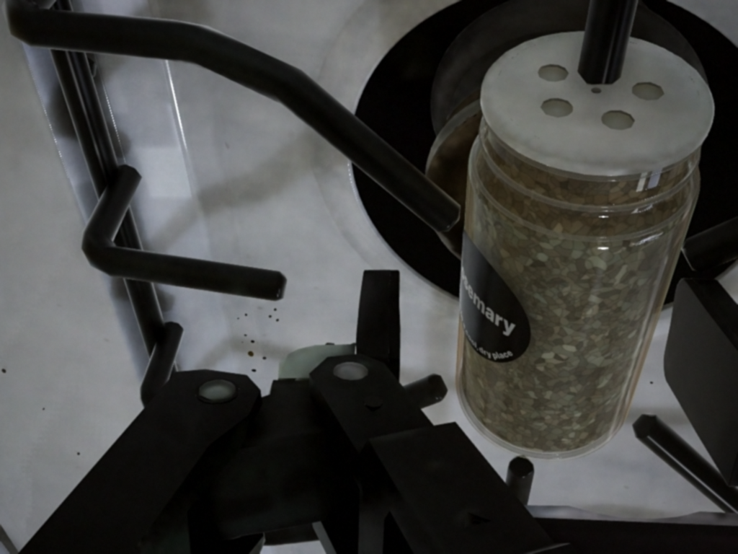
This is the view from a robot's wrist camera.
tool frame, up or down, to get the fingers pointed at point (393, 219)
down
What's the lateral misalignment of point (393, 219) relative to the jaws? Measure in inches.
1.0 inches to the left
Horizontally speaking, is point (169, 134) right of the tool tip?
nope
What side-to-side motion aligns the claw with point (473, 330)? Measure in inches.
0.4 inches to the left
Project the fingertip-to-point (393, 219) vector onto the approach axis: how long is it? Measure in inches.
about 5.4 inches
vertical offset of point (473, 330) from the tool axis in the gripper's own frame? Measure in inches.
0.3 inches down
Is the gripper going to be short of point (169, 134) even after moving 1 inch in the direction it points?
yep
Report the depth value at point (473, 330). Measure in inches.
about 7.1 inches
